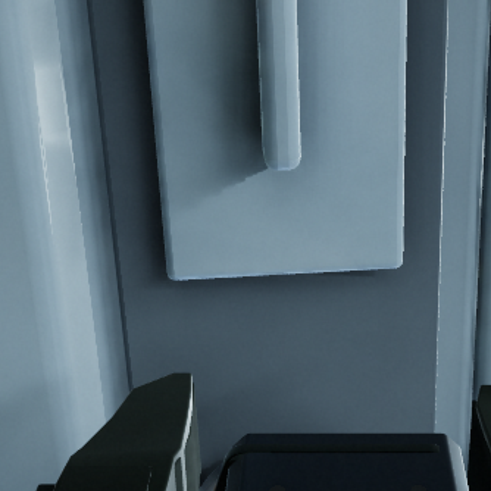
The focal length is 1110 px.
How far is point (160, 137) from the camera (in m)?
0.22
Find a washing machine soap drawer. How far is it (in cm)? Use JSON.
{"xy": [324, 61], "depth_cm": 21.2}
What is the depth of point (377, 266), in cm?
23.3
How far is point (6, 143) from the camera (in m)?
0.20
